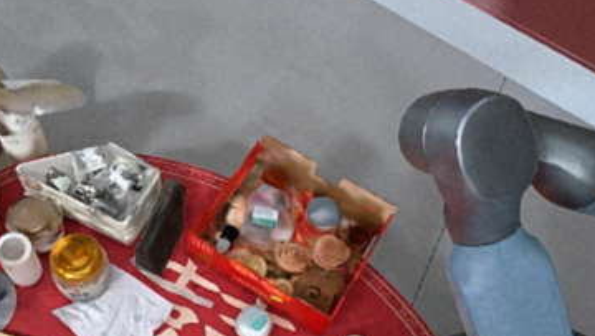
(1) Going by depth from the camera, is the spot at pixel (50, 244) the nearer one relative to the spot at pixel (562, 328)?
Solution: no
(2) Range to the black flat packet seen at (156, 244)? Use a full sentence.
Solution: The black flat packet seen at (156, 244) appears at a camera distance of 104.3 cm.
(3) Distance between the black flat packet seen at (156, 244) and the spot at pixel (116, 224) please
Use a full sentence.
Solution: The Euclidean distance from the black flat packet seen at (156, 244) to the spot at pixel (116, 224) measures 8.1 cm.
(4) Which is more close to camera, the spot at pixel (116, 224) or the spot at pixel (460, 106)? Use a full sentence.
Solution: Of the spot at pixel (116, 224) and the spot at pixel (460, 106), the one in front from the camera's view is the spot at pixel (460, 106).
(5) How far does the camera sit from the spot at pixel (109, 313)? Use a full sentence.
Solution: Seen from the camera, the spot at pixel (109, 313) lies at a depth of 102.1 cm.
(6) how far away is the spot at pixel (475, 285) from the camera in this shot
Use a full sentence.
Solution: In this image, the depth of the spot at pixel (475, 285) is roughly 63.5 cm.
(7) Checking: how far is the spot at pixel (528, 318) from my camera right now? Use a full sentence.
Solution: In this image, the depth of the spot at pixel (528, 318) is roughly 64.5 cm.
